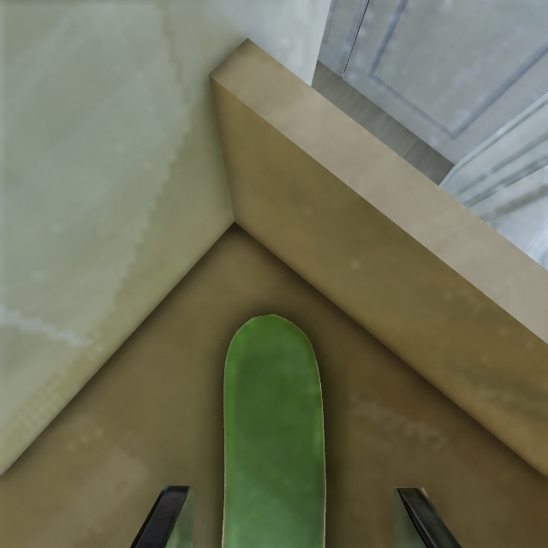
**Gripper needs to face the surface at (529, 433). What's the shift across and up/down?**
Right: 7.4 cm, up: 1.6 cm.

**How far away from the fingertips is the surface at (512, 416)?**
~7.1 cm.

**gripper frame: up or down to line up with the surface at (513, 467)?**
Down.

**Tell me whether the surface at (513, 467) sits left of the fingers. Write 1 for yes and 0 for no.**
0

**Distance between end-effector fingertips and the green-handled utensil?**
~1.6 cm.

